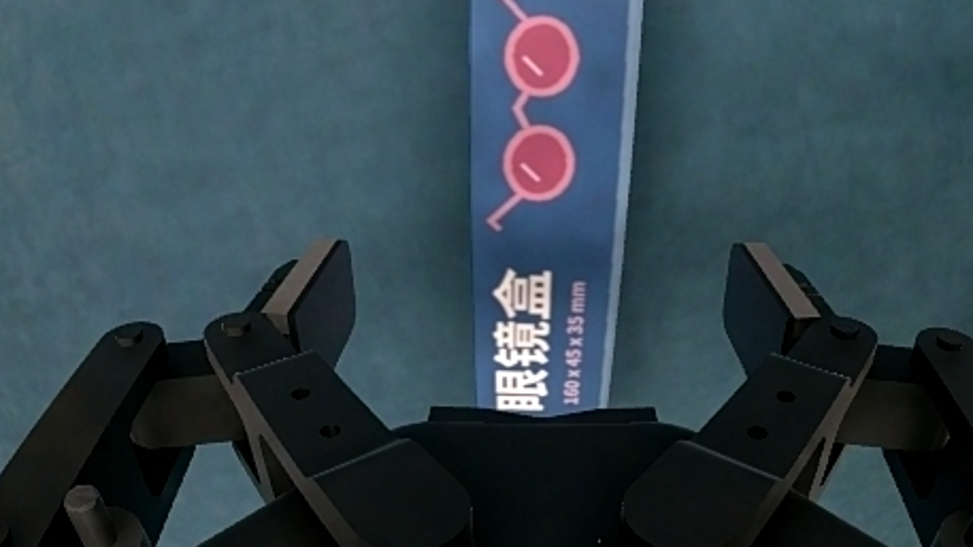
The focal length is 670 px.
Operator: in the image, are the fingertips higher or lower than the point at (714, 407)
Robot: higher
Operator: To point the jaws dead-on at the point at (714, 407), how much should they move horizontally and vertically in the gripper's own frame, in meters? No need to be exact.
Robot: 0.07 right; 0.10 down
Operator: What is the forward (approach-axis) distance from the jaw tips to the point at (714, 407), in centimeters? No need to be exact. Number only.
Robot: 7
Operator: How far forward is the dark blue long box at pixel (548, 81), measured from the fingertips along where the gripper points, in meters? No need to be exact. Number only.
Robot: 0.04
